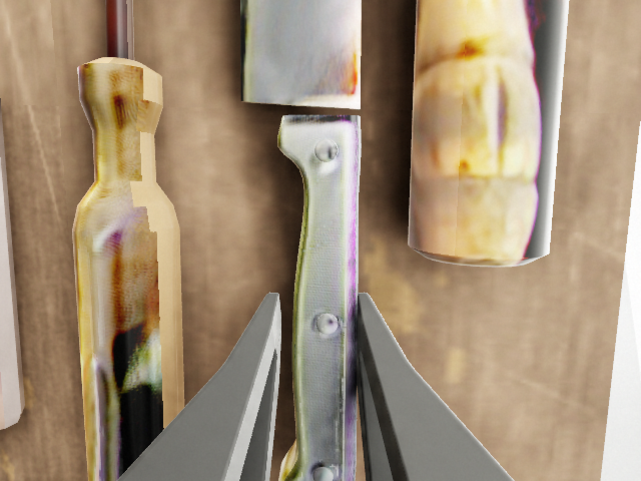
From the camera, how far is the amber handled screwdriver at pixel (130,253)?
4.3 inches
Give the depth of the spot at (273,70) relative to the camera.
4.4 inches
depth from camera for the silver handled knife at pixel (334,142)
4.2 inches
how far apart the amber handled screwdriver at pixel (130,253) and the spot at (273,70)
2.4 inches
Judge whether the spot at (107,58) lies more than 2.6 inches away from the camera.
Yes
